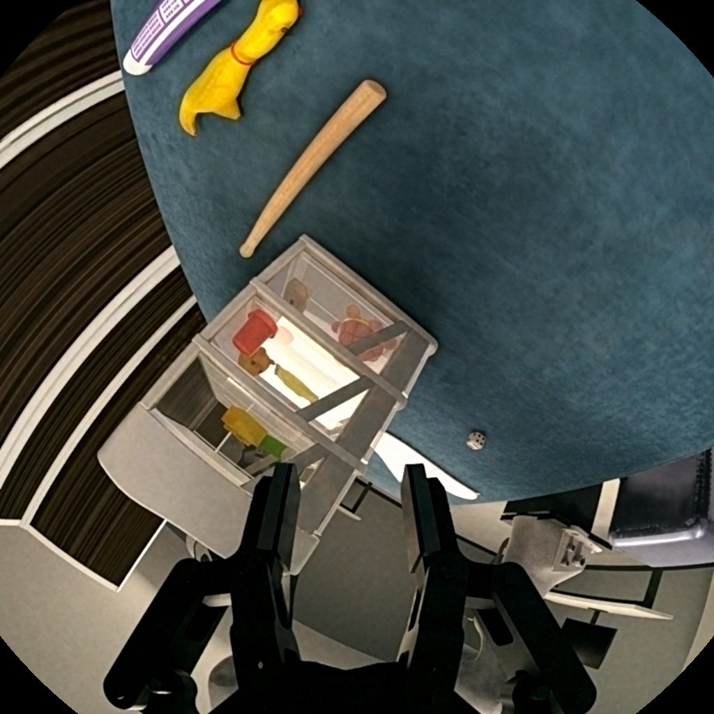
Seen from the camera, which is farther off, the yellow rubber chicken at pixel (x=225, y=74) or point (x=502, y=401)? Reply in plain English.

Of the yellow rubber chicken at pixel (x=225, y=74) and point (x=502, y=401), the more distant from the viewpoint is point (x=502, y=401).

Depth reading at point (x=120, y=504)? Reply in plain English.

The depth of point (x=120, y=504) is 83.0 cm.

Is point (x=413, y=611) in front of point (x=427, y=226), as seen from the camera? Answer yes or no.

Yes

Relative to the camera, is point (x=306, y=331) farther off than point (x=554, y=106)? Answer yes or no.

Yes

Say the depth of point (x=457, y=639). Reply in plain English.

From the viewpoint of this photo, point (x=457, y=639) is 5.1 cm away.

